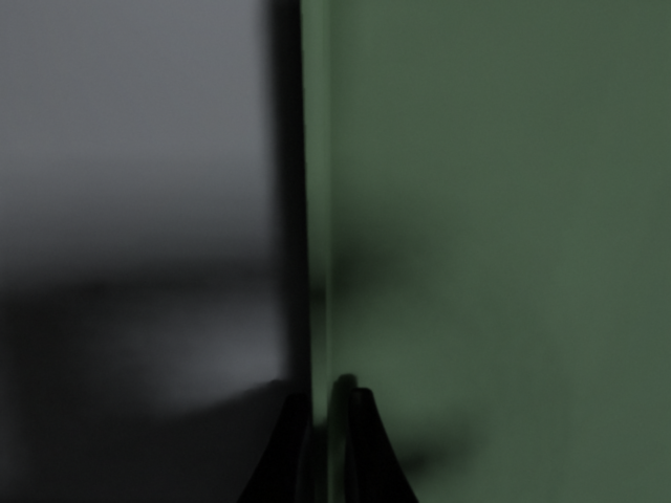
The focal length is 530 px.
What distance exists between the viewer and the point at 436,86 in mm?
107

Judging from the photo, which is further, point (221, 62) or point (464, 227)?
point (464, 227)

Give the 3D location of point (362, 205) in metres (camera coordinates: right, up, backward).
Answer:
(0.006, 0.010, -0.115)

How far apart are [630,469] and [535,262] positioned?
12.0cm

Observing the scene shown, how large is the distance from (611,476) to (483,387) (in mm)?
89

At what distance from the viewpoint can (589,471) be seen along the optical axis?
0.641 ft

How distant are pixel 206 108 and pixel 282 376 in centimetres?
7.2

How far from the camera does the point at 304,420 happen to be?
0.120 meters

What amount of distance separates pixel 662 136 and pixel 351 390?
0.317 feet

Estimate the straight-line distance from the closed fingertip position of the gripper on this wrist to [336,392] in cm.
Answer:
0.6

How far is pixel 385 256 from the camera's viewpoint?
0.123 m

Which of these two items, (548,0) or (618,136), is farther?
(618,136)

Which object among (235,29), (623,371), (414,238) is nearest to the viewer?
(235,29)

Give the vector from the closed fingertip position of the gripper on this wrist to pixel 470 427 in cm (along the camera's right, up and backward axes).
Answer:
(4.3, -1.2, -2.7)

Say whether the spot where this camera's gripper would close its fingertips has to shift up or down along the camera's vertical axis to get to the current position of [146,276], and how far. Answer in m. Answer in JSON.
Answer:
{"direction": "up", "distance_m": 0.036}

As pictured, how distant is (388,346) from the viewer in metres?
0.137

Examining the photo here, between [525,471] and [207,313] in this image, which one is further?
[525,471]

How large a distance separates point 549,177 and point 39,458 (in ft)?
0.462

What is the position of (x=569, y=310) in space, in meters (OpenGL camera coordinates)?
(0.066, -0.017, -0.150)

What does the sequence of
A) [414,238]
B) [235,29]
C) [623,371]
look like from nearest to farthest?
[235,29]
[414,238]
[623,371]

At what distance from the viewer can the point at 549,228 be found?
0.133 m

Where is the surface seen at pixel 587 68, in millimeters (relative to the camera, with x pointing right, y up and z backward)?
(54, 39, -114)

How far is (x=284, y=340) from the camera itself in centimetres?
13.3

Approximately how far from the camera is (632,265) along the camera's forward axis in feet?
0.485

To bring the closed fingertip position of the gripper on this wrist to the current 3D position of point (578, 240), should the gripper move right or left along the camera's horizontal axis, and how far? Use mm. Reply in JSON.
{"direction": "right", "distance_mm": 65}

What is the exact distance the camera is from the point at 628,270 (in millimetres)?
148

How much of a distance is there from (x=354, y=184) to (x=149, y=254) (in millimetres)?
46
